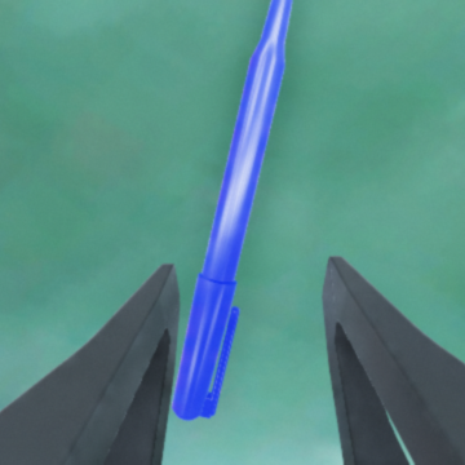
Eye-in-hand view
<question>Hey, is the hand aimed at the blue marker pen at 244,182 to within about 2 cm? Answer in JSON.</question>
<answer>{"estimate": true}</answer>
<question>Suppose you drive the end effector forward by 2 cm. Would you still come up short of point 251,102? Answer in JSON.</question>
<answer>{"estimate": true}</answer>
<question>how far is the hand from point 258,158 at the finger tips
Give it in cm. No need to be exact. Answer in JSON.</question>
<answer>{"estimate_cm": 4}</answer>
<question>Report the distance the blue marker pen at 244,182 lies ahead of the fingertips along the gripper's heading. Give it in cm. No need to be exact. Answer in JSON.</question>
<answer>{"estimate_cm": 3}</answer>
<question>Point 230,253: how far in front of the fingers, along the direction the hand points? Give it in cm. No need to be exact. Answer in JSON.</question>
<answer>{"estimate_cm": 2}</answer>
